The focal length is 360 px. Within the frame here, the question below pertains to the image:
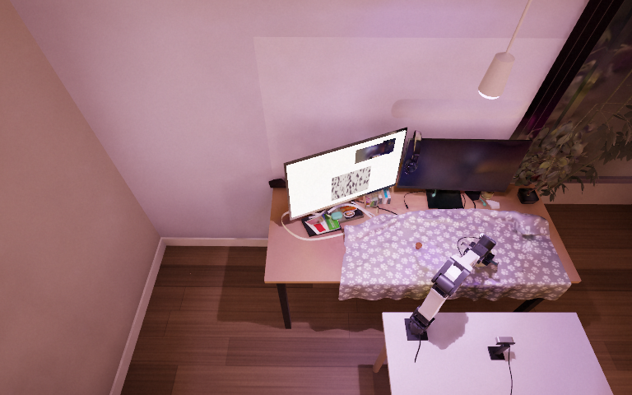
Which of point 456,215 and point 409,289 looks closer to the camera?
point 409,289

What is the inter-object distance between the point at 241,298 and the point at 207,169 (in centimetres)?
95.6

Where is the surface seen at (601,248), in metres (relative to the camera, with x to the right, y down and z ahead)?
(2.165, 0.389, 2.726)

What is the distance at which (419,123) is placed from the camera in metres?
1.80

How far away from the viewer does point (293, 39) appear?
4.809 ft

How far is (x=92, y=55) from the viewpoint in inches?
60.34

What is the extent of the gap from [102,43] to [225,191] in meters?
1.01

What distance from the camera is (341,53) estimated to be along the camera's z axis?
1.51 meters

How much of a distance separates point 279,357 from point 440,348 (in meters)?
1.09

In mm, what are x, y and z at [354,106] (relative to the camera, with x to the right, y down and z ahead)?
(183, -436, 1726)

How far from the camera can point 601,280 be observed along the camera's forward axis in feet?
8.42

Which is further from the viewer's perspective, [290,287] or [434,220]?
[290,287]

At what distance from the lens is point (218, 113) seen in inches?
69.52

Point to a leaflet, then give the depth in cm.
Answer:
(314, 224), 194.8 cm

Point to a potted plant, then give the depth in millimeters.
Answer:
(552, 177), 1827 millimeters

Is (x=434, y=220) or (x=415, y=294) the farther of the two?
(x=434, y=220)

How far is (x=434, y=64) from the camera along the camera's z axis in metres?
1.55

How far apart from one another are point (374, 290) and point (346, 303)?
28.67 inches

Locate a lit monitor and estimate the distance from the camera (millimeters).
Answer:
[356,163], 1728 millimeters

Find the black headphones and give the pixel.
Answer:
(410,164)

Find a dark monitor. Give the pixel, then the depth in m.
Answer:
[452,157], 1.809 m

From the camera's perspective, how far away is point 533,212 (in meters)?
2.02
